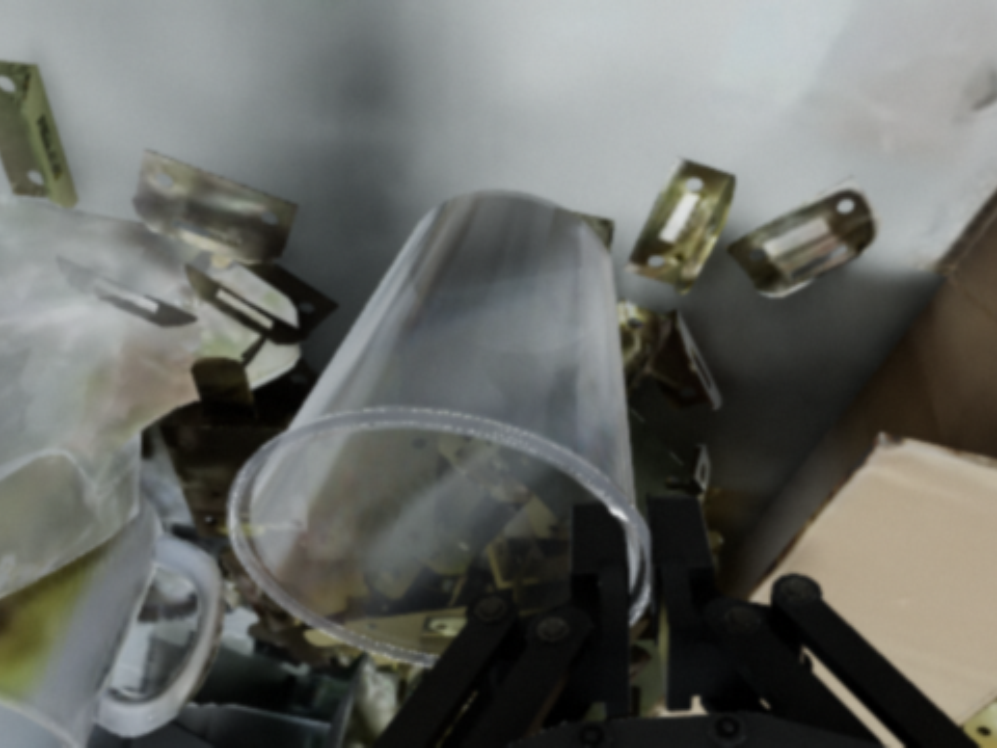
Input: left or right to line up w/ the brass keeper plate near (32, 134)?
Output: left
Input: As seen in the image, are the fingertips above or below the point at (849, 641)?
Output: above
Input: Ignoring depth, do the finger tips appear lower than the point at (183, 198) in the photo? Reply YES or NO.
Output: YES
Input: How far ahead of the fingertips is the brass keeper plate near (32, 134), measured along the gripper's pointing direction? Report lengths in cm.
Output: 11.4 centimetres
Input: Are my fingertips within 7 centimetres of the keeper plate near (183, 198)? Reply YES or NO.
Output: NO
